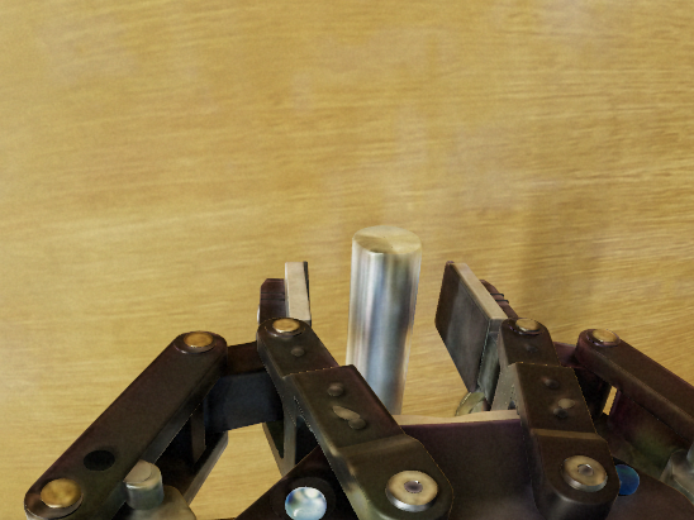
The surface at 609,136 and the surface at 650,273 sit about 78 mm from each other.
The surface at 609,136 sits 205 mm from the camera.
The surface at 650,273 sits 244 mm from the camera.
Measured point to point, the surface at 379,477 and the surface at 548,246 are 173 mm apart.
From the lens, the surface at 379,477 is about 71 mm away.
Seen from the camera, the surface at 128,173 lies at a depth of 170 mm.
